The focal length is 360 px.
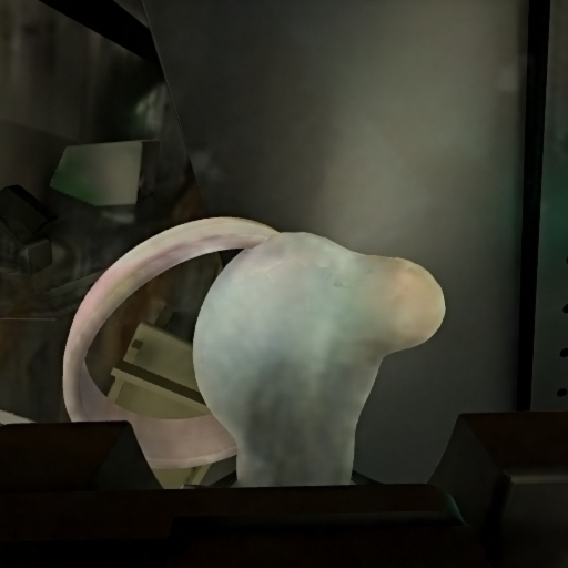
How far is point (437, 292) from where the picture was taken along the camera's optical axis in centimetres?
8.1

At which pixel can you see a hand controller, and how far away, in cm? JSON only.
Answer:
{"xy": [254, 373], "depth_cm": 8.4}

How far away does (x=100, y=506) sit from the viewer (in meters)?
0.036

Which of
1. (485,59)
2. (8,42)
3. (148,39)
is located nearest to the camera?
(485,59)

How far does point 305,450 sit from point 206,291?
3.006 feet

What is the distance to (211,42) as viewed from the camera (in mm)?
143

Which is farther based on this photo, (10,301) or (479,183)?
(10,301)

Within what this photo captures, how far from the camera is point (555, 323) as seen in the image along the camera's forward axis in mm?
175

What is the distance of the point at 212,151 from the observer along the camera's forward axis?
158mm

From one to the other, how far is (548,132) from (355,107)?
0.077 m

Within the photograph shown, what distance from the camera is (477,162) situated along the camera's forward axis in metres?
0.159

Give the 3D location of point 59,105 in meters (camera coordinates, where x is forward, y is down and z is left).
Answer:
(0.810, -0.402, 0.508)

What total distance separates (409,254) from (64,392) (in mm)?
151

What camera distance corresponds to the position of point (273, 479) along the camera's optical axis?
98 millimetres

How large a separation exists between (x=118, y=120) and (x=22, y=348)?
724 mm

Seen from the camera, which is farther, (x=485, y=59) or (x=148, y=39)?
(x=148, y=39)

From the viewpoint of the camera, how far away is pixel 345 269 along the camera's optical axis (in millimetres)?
83

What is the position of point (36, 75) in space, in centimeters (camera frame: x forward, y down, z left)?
(78.7, -45.7, 54.5)
